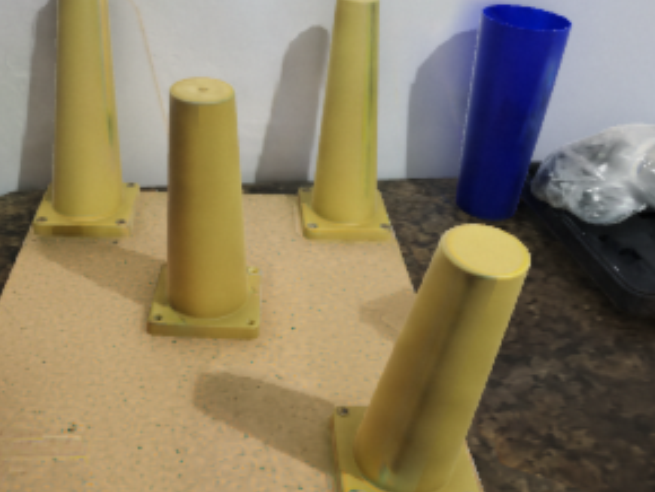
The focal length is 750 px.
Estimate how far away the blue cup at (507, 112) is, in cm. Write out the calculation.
Real size: about 16.4 cm
Opposite edges: (486, 221), (528, 6)
Apparent size = sqrt((528 - 486)^2 + (221 - 6)^2) = 219 px
Depth = focal length * real size / apparent size = 750 * 16.4 / 219 = 56.2 cm
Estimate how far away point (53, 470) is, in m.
0.334
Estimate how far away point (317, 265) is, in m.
0.493
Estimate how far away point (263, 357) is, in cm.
41.1
